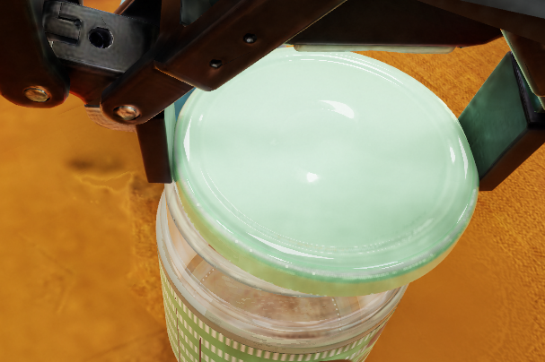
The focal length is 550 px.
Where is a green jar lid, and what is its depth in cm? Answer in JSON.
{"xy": [348, 187], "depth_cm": 14.5}
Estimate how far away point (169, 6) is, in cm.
10.4
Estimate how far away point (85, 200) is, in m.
0.29
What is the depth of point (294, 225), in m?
0.14
